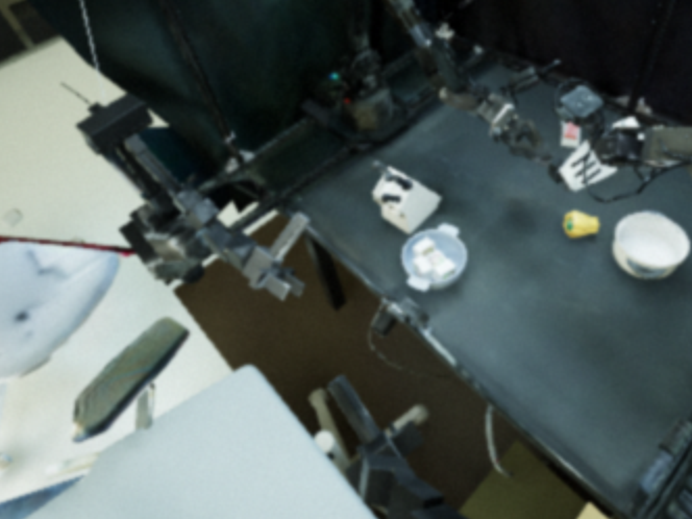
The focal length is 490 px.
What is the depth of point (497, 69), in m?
1.371
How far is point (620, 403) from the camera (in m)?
0.763
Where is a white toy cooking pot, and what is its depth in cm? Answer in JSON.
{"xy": [636, 244], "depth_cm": 94.3}
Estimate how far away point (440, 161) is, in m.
1.163
